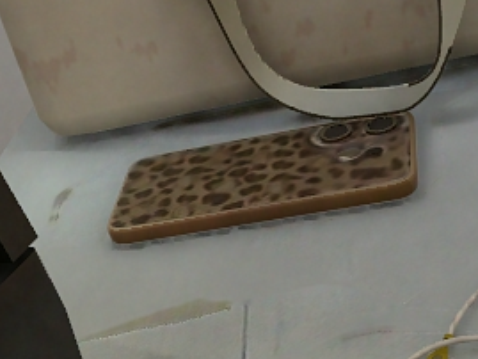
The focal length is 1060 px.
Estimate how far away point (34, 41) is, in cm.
58.7
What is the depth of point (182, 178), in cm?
53.6
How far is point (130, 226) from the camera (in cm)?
51.1
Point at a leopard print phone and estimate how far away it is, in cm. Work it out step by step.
Position in the image: (317, 167)
Opposite edges: (115, 203), (417, 152)
Size in the image = sqrt((417 - 115)^2 + (203 - 152)^2) = 306 px
Physical size ≈ 15.1 cm
Distance = focal length * physical size / size in the image = 1060 * 15.1 / 306 = 52.3 cm
